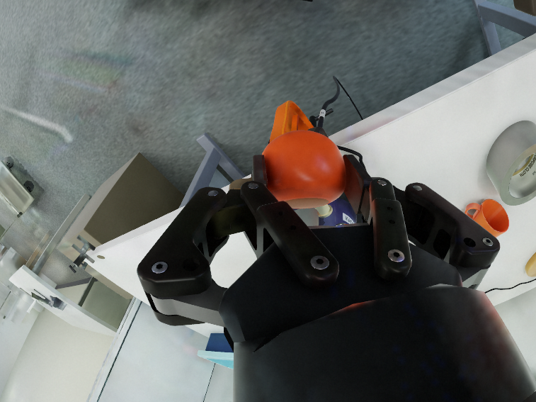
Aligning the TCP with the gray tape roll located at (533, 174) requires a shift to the right.
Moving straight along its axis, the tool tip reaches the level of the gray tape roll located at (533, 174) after 2in.
